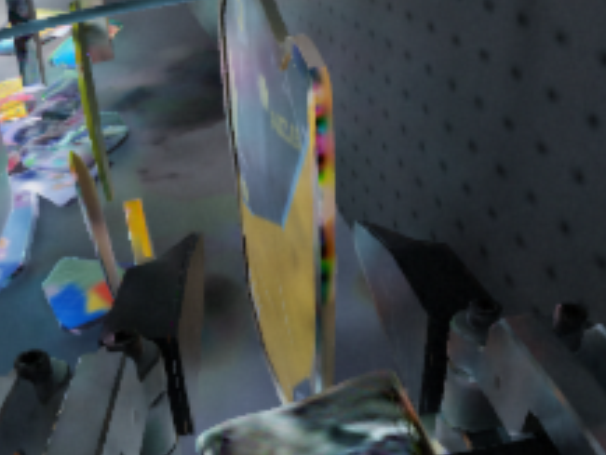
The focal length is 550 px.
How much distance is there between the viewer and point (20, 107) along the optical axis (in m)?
0.737

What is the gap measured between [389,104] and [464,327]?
0.303 metres

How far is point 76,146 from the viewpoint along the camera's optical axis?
22.78 inches

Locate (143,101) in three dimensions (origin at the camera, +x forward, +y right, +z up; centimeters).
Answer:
(74.5, -22.2, 17.9)

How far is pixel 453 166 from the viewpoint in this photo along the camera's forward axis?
30.2 centimetres

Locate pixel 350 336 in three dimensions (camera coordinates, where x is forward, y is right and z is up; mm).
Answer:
(386, 34, -77)

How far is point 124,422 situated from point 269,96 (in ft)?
0.515

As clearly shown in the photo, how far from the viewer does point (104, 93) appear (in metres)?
0.783

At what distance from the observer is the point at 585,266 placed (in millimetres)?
212

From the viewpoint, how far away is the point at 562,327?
0.074 m

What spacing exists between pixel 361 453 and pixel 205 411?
0.200 meters

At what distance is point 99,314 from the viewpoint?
38.9 centimetres

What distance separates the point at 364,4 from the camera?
1.179 ft

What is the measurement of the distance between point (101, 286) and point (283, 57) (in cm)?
30.9

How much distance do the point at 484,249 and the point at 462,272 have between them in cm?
20.3

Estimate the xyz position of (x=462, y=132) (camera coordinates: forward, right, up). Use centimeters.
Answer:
(28.6, 8.6, 5.0)

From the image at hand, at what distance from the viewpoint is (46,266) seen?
1.478 ft

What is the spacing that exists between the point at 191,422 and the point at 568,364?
6.0cm
